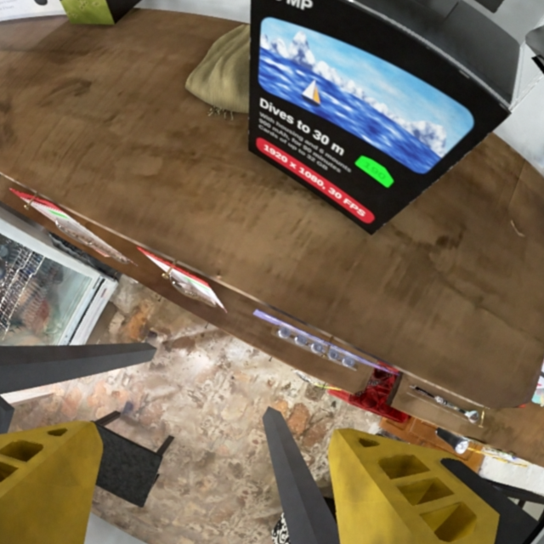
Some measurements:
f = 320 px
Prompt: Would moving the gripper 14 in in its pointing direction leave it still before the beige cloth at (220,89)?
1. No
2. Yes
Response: 1

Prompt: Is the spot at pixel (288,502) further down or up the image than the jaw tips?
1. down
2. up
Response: 1

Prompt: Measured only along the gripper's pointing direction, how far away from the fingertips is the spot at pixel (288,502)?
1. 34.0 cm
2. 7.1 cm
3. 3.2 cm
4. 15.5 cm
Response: 4

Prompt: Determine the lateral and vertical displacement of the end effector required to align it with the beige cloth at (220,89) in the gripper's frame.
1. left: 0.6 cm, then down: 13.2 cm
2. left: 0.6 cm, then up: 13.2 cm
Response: 2

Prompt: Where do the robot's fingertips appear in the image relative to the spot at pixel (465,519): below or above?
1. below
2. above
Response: 2

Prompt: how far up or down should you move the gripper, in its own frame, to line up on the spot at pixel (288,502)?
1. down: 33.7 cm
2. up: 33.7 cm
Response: 1

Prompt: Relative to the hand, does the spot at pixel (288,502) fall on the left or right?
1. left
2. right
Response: 2

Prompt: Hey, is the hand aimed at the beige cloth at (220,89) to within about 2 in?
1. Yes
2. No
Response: 2

